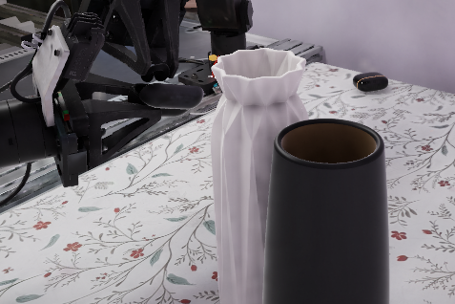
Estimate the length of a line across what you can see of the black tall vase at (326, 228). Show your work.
True span ≈ 8.1 cm
Edges: (266, 228), (388, 228)
Span in the image = 388 − 266 = 122 px
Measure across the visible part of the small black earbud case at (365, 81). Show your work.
True span ≈ 5.6 cm
Edges: (352, 81), (388, 81)
Span in the image = 388 − 352 = 36 px
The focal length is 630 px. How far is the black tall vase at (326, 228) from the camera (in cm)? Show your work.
Distance = focal length × true span ÷ span in the image = 630 × 8.1 ÷ 122 = 41.8 cm
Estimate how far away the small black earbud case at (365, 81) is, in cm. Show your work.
Distance = focal length × true span ÷ span in the image = 630 × 5.6 ÷ 36 = 98.0 cm
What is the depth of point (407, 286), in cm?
59.6
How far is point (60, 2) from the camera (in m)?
0.549
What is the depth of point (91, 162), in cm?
57.0
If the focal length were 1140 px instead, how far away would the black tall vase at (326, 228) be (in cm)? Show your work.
Distance = focal length × true span ÷ span in the image = 1140 × 8.1 ÷ 122 = 75.7 cm
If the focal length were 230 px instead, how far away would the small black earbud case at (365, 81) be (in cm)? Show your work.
Distance = focal length × true span ÷ span in the image = 230 × 5.6 ÷ 36 = 35.8 cm
